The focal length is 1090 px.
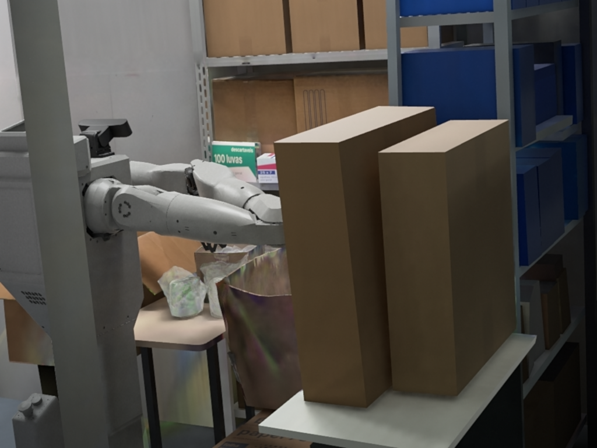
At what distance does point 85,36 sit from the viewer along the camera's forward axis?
14.000 ft

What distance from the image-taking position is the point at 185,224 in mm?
2803

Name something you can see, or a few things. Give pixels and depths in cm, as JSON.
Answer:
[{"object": "carton", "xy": [448, 226], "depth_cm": 234.1}]

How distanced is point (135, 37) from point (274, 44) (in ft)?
2.132

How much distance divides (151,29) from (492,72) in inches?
67.05

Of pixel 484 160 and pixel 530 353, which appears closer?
pixel 484 160

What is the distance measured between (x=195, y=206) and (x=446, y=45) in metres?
1.257

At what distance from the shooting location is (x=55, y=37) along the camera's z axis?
97.42 inches

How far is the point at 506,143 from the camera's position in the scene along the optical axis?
2734 millimetres

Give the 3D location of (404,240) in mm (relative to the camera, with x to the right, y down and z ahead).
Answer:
(232, 36, 2389)

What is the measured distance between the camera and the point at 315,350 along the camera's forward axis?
95.41 inches

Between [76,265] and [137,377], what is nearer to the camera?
[76,265]

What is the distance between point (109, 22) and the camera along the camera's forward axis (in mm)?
4203

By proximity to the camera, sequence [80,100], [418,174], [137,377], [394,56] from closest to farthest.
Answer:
1. [418,174]
2. [394,56]
3. [137,377]
4. [80,100]

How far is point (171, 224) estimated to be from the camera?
2.829 m

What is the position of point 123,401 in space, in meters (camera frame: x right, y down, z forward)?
(-0.500, 0.506, 3.121)

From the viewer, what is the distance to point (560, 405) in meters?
3.552

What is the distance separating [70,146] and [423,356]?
939 mm
